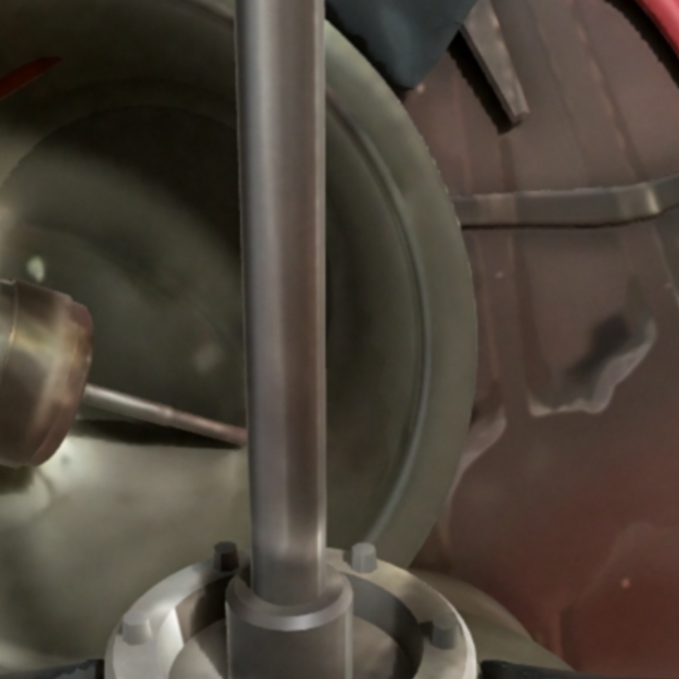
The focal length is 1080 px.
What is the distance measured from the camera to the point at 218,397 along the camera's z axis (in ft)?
1.03

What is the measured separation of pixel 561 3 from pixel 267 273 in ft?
0.69

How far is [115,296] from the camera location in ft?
1.02

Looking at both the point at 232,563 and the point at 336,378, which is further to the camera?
the point at 336,378

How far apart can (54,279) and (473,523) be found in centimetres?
14.1

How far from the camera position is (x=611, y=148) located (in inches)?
11.46

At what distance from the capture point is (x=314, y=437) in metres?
0.11

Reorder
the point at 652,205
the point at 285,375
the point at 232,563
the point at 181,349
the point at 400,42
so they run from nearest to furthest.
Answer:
the point at 285,375
the point at 232,563
the point at 400,42
the point at 652,205
the point at 181,349

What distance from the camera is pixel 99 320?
0.31m

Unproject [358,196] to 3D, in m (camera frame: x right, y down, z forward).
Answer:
(0.005, -0.036, 0.272)

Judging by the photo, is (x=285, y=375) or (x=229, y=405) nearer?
(x=285, y=375)

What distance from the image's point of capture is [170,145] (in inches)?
11.84

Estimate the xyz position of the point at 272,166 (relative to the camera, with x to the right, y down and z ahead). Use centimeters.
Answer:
(-0.6, -1.6, 9.8)

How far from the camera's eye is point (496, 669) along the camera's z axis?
0.404 feet

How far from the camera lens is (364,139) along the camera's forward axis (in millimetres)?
224

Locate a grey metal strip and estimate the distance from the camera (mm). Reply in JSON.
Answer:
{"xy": [642, 206], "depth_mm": 290}

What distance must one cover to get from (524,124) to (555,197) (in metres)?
0.02

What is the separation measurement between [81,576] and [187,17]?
150mm
